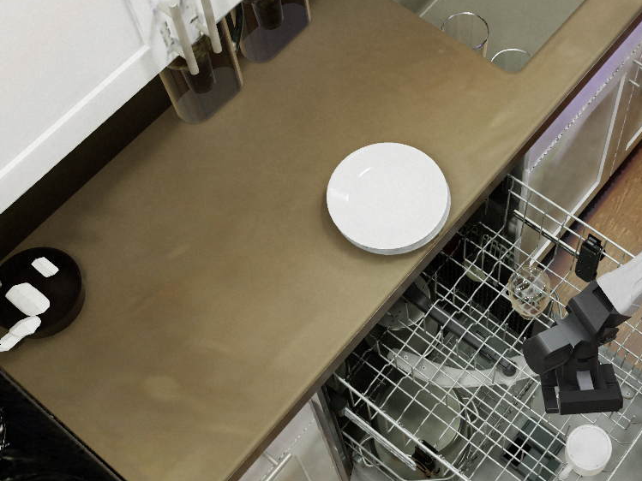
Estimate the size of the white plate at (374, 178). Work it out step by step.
Physical span ≈ 20.3 cm
Edge pixels: (326, 195), (447, 195)
Apparent span = 447 − 326 = 121 px
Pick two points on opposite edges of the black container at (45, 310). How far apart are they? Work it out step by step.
Physical span ≈ 15.3 cm
Edge pixels: (42, 247), (42, 337)
Apparent span = 337 − 247 = 90 px
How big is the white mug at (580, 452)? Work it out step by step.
Physical span ≈ 7.8 cm
Edge pixels: (564, 449), (610, 458)
Apparent span = √((610 − 564)² + (458 − 449)²) = 47 px
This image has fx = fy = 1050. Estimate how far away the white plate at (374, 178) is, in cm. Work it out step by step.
Distance from the camera = focal length × physical span ÷ apparent span = 1050 × 20.3 ÷ 121 = 176.2 cm
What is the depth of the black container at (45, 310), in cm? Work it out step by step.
Distance from the camera = focal length × physical span ÷ apparent span = 1050 × 15.3 ÷ 90 = 178.5 cm
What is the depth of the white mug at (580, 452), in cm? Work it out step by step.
Distance from the camera = focal length × physical span ÷ apparent span = 1050 × 7.8 ÷ 47 = 174.3 cm
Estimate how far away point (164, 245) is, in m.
1.78
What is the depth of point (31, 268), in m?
1.75
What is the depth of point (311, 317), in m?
1.71
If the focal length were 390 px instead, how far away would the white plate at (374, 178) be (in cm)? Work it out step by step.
Distance from the camera = focal length × physical span ÷ apparent span = 390 × 20.3 ÷ 121 = 65.4 cm
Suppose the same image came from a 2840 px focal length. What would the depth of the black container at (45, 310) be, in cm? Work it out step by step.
Distance from the camera = focal length × physical span ÷ apparent span = 2840 × 15.3 ÷ 90 = 482.8 cm
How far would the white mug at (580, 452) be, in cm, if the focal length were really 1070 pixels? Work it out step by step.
Distance from the camera = focal length × physical span ÷ apparent span = 1070 × 7.8 ÷ 47 = 177.6 cm
